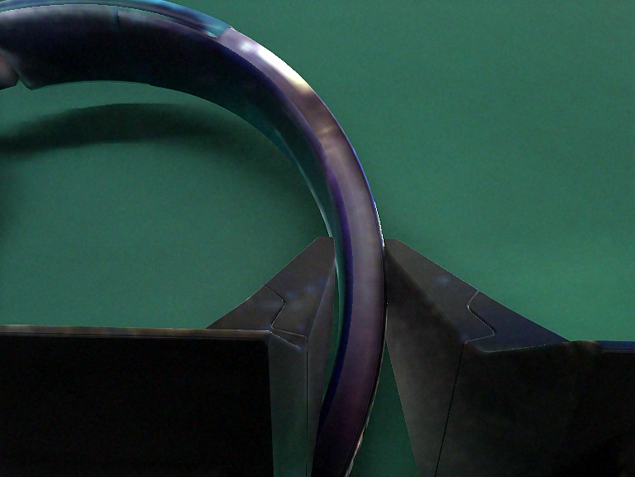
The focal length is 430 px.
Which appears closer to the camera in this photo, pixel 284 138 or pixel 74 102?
pixel 284 138

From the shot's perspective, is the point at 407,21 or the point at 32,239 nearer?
the point at 32,239

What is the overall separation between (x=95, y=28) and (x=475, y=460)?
14.9cm

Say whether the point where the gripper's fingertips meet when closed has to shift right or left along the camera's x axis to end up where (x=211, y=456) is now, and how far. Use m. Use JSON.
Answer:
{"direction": "left", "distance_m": 0.019}

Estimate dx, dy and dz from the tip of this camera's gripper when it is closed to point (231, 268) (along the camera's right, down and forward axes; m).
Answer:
(-0.036, 0.005, 0.027)

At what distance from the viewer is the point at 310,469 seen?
76 mm

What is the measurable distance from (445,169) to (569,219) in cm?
4.4

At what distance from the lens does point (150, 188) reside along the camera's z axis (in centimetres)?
15.0

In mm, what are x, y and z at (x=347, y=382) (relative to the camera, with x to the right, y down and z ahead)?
(6, 29, 86)

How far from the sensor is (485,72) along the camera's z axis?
0.18m

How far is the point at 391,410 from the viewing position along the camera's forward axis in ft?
0.39

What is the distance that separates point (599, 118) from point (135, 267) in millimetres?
178

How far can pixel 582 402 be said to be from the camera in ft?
0.12

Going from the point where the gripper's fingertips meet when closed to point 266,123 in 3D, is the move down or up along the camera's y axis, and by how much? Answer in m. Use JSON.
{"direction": "up", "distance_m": 0.041}

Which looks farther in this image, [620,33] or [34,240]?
[620,33]

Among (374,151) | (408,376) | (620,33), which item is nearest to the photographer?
(408,376)

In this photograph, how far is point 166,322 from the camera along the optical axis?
0.422 ft

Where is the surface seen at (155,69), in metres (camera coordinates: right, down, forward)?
(-0.054, -0.056, 0.143)

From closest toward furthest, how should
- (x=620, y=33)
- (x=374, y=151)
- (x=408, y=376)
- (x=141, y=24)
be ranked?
(x=408, y=376)
(x=141, y=24)
(x=374, y=151)
(x=620, y=33)

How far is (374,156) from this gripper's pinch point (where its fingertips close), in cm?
6.0

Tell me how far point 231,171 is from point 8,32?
3.03 inches

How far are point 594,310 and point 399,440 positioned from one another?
0.238ft

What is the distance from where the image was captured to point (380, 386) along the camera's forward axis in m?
0.12

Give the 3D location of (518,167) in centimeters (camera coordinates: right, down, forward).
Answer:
(7.2, -2.6, 15.6)

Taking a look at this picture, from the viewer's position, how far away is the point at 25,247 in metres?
0.14

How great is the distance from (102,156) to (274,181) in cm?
6.3

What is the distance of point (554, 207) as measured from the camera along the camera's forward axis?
0.486ft
